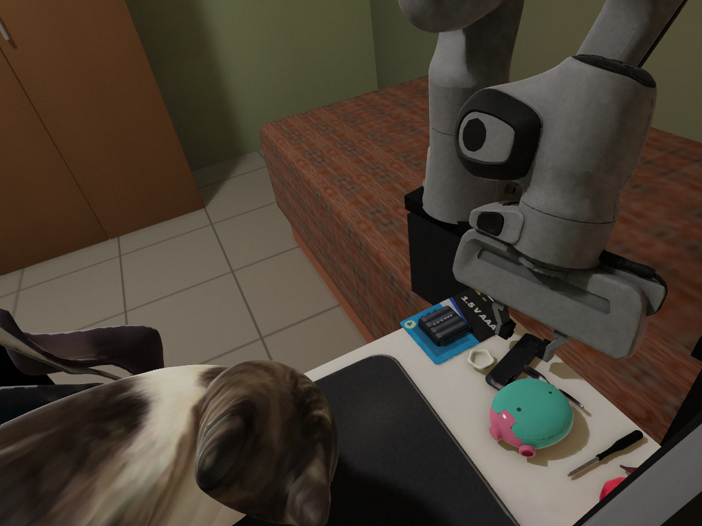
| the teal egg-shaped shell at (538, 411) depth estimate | 43.2 cm. |
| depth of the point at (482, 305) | 59.5 cm. |
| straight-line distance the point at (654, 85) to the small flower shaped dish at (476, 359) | 31.7 cm. |
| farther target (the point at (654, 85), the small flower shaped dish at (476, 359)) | The small flower shaped dish at (476, 359). |
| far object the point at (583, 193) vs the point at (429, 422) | The point at (429, 422). |
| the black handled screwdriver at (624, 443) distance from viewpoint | 42.3 cm. |
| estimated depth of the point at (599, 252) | 42.1 cm. |
